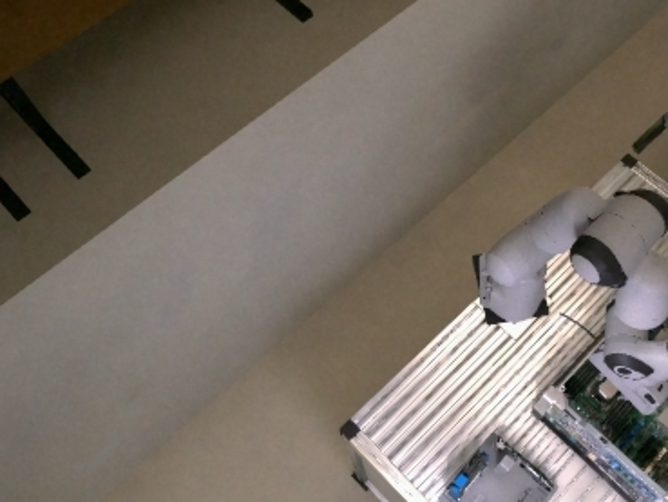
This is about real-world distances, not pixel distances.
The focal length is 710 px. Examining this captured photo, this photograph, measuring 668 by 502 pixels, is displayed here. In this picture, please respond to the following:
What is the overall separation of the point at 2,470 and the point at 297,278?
1.05m

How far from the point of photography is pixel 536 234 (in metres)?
1.46

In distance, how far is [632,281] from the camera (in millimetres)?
1273

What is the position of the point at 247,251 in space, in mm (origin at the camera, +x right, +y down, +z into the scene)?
(-255, 0, 2173)

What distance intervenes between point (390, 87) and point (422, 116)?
31.1 cm

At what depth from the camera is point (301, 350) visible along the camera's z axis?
2838 mm

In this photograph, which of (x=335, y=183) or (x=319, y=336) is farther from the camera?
(x=319, y=336)

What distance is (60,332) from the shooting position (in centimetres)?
180.9

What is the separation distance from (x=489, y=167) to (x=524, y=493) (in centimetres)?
175.4

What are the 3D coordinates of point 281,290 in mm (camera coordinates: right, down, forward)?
(-180, 139, 2536)

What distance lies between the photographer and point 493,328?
1907 millimetres

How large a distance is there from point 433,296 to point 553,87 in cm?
109.2

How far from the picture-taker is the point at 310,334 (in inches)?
112.78

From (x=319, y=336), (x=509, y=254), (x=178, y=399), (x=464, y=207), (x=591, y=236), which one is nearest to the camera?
(x=591, y=236)

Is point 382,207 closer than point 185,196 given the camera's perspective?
No

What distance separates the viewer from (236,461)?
267.3cm

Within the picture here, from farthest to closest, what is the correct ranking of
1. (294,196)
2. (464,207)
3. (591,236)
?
1. (464,207)
2. (294,196)
3. (591,236)

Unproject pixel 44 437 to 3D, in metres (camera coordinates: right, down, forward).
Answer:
(-0.801, 0.521, 2.094)

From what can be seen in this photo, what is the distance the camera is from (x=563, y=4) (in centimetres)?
256.9

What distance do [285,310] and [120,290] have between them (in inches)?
35.30

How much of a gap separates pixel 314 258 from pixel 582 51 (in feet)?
5.08

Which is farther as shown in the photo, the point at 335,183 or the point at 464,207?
the point at 464,207

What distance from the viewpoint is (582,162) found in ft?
10.19
